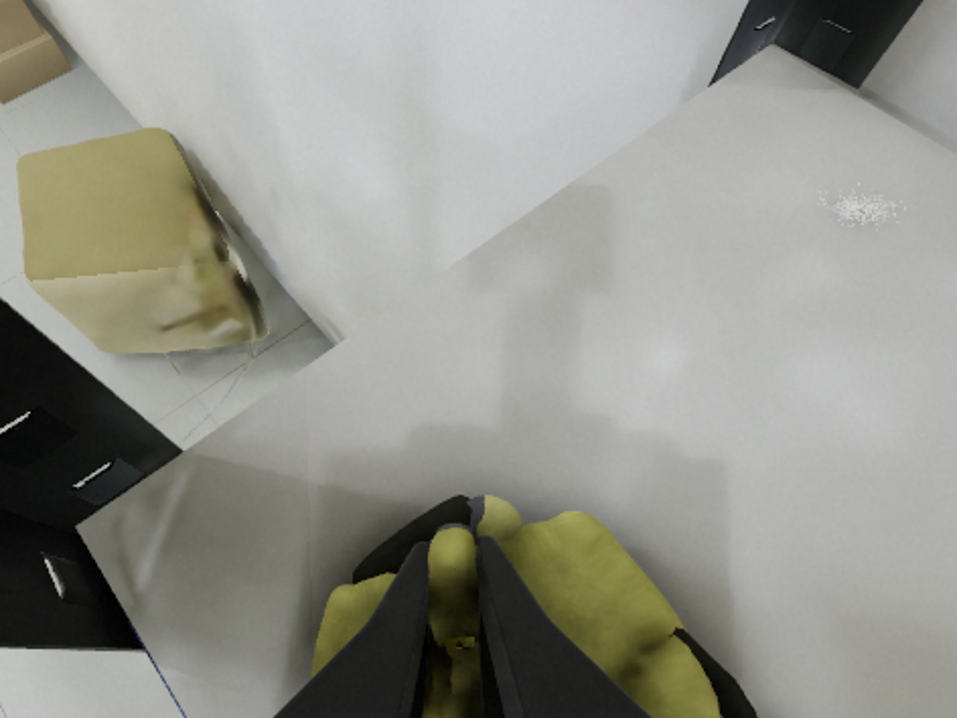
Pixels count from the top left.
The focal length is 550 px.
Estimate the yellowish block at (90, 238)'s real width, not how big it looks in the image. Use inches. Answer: 15.3
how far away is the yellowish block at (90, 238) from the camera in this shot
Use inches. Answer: 42.2
